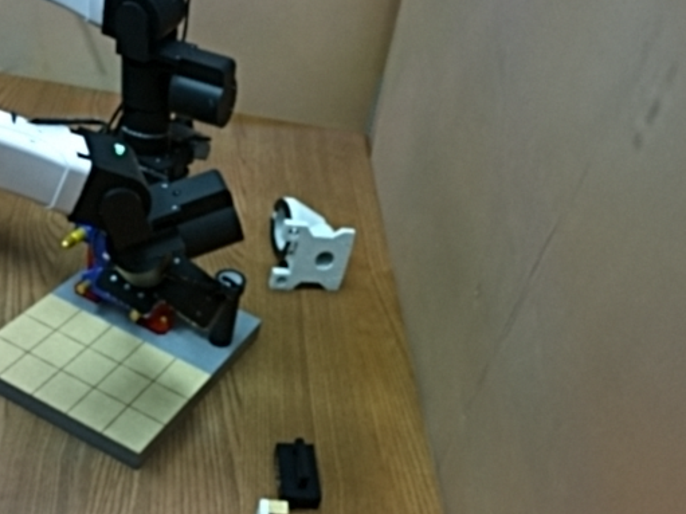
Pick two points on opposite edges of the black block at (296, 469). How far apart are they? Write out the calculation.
Actual span ≈ 7.8 cm
Opposite edges: (293, 443), (301, 508)
Span in pixels = √((301 - 293)² + (508 - 443)²) = 65 px
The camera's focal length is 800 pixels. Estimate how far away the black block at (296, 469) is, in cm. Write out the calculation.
Depth = focal length × actual span / span in pixels = 800 × 7.8 / 65 = 96.0 cm
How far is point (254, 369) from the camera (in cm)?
110.4
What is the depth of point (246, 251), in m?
1.299
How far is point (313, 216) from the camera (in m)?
1.265
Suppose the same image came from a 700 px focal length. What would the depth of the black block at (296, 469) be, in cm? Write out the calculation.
Depth = focal length × actual span / span in pixels = 700 × 7.8 / 65 = 84.0 cm
